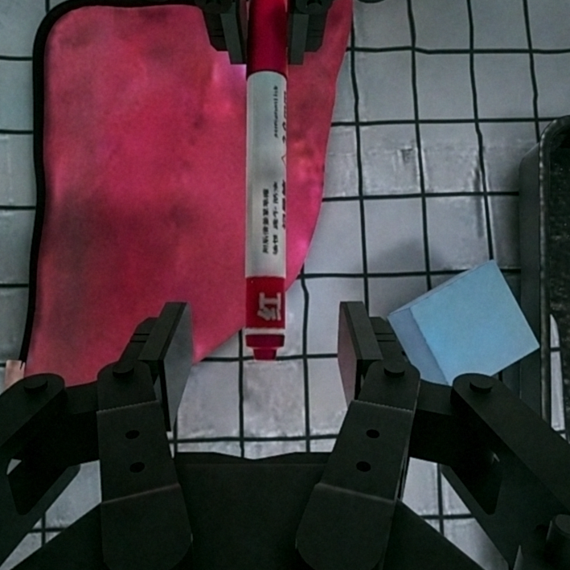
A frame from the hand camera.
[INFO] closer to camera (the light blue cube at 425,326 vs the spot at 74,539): The spot at 74,539.
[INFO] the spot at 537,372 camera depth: 30.2 centimetres.
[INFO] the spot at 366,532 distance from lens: 7.6 centimetres.
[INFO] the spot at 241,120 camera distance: 33.5 centimetres.
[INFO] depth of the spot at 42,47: 33.6 centimetres.
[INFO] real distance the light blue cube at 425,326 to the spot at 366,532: 21.2 centimetres.
